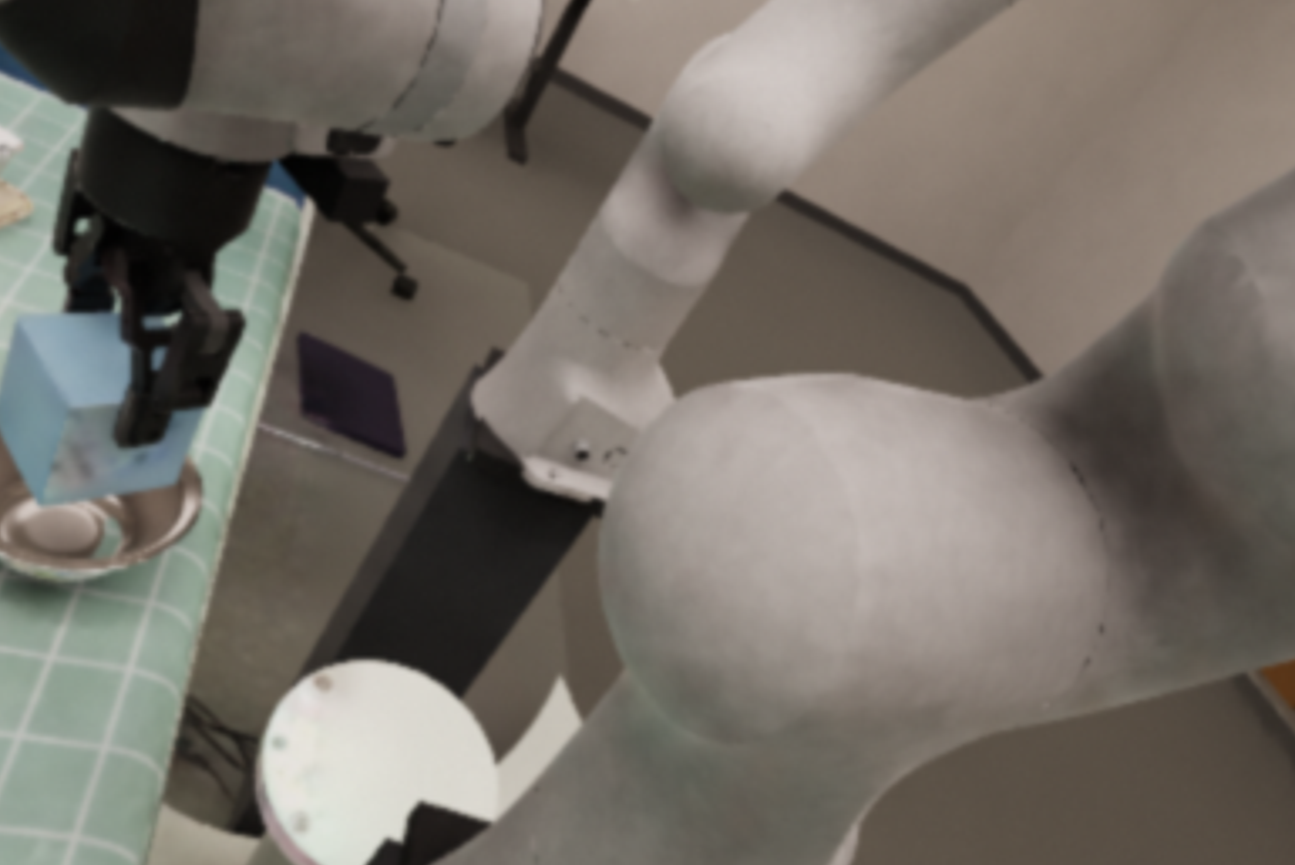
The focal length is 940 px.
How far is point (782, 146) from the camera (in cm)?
62.0
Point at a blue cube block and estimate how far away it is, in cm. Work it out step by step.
Pixel: (68, 368)
Edge pixels: (99, 313), (99, 498)
Span in the image = 498 - 313 = 185 px
Actual span: about 9.5 cm
Depth = focal length * actual span / span in the image = 940 * 9.5 / 185 = 48.3 cm
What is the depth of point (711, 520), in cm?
22.5
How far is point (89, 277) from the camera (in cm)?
47.6
